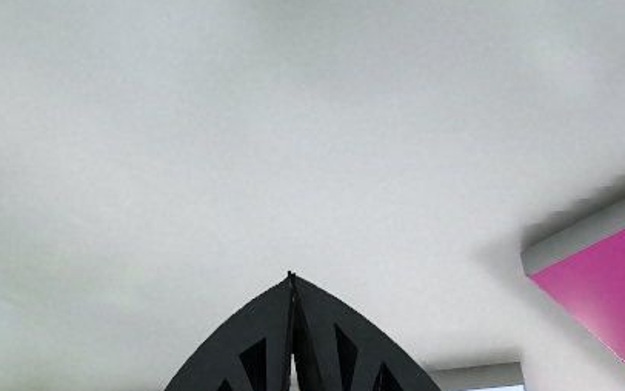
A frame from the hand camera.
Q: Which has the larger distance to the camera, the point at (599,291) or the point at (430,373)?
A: The point at (430,373).
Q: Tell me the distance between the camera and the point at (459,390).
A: 232 mm.
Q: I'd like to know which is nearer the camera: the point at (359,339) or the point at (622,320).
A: The point at (359,339).
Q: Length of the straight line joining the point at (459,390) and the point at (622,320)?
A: 49 mm.
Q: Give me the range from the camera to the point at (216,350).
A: 126 mm.
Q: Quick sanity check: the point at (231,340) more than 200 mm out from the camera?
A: No.
